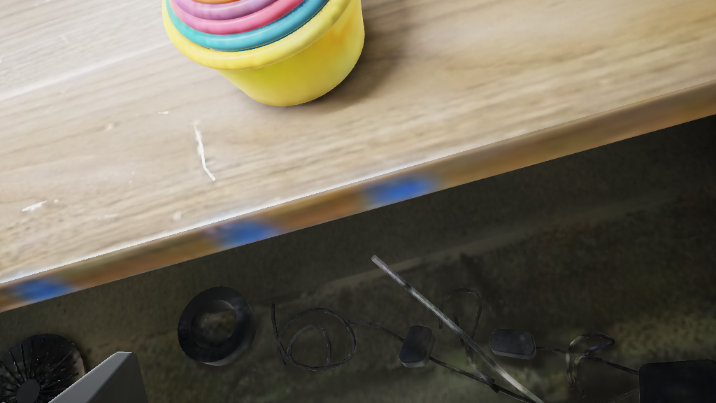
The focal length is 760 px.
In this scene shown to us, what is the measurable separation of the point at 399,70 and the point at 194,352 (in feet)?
3.315

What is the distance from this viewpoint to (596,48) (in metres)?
0.302

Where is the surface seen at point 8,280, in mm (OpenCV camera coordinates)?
(-156, 35, 336)

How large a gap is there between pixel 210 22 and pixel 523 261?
0.975m

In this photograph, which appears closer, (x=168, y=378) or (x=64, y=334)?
(x=168, y=378)

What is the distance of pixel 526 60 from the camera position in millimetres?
309

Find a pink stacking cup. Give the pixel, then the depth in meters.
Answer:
(256, 17), 0.280 meters

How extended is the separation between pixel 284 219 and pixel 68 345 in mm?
1166

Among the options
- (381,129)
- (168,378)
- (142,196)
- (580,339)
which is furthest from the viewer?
(168,378)

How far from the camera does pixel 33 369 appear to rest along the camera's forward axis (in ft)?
4.432

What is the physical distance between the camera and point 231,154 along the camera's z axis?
0.332m

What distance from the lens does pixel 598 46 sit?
30.2 centimetres

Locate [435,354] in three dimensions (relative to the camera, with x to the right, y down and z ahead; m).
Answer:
(0.119, 0.235, 1.167)

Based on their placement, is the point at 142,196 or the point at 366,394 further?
the point at 366,394

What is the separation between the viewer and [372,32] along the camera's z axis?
13.39 inches

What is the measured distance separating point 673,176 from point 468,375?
44.7 centimetres

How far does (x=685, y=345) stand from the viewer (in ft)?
3.498

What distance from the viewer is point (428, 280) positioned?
1.226 meters
